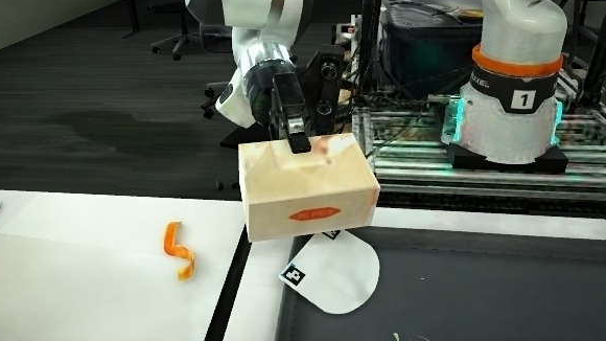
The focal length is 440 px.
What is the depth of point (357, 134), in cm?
85.2
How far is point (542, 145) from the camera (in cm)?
69.9
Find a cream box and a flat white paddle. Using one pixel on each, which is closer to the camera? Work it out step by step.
Cream box: at (336, 199), depth ≈ 44.1 cm
Flat white paddle: at (332, 260), depth ≈ 51.6 cm
Compare the depths: 44.1 < 51.6
Answer: cream box
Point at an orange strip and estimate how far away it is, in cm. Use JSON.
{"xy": [185, 252], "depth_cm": 57.6}
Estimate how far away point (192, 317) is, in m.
0.492
